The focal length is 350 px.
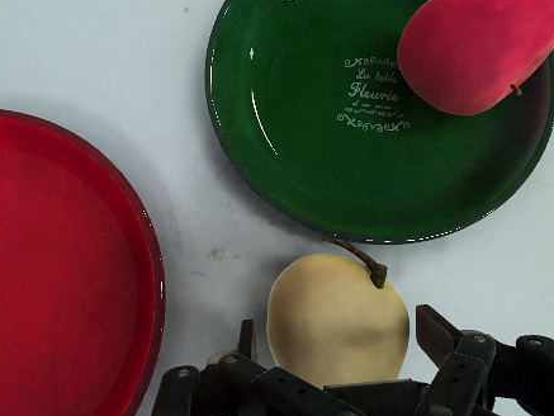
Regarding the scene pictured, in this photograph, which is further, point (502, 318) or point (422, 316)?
point (502, 318)

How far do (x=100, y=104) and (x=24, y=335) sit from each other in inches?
6.55

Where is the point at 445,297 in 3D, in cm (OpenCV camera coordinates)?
(11.2, 6.0, 23.5)

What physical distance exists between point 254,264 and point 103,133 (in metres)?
0.145

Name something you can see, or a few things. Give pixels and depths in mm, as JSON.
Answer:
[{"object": "red round fruit", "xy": [457, 67], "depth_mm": 197}]

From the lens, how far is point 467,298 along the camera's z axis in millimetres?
235

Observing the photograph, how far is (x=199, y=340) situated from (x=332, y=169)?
5.79 inches

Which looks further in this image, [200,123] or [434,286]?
[200,123]

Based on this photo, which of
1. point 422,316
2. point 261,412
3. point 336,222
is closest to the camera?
point 261,412

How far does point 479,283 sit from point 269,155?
0.166 metres

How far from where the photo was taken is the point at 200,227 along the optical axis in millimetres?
243

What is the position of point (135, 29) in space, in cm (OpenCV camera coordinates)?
(-10.8, -13.5, 27.1)

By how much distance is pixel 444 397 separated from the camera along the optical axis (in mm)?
103

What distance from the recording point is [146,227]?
0.679 feet

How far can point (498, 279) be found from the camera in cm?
23.8

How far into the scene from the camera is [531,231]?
9.60 inches

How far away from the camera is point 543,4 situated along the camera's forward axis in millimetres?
177

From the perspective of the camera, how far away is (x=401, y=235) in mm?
212
